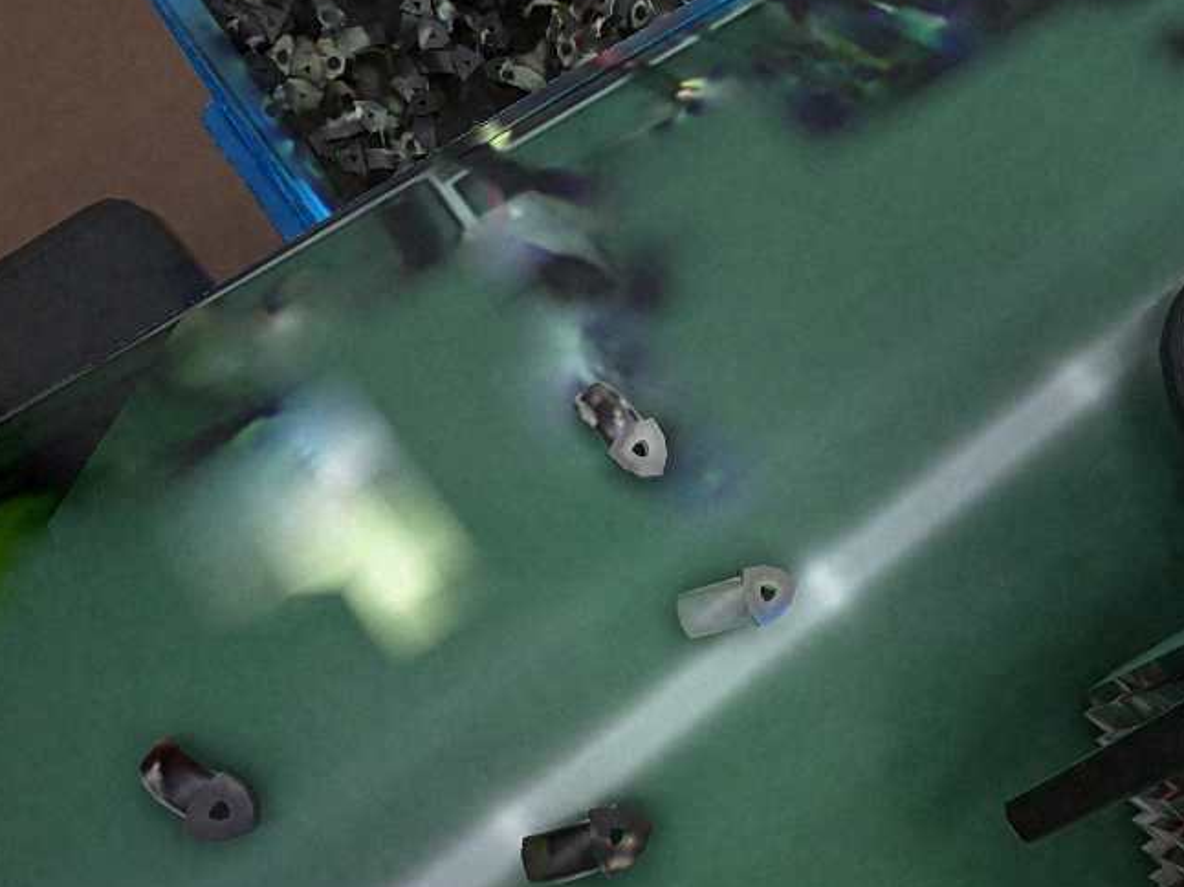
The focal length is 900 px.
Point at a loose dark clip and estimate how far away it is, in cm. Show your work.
Location: (576, 842)
Edge pixels: (520, 856), (650, 834)
Size in the image = √((650 - 520)² + (856 - 834)²) = 132 px
Physical size ≈ 3.6 cm
Depth = focal length × physical size / size in the image = 900 × 3.6 / 132 = 24.5 cm
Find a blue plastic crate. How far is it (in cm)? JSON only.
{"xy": [303, 165], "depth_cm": 48.2}
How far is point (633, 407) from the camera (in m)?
0.283
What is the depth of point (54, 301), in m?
0.804
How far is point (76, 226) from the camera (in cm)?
82.6
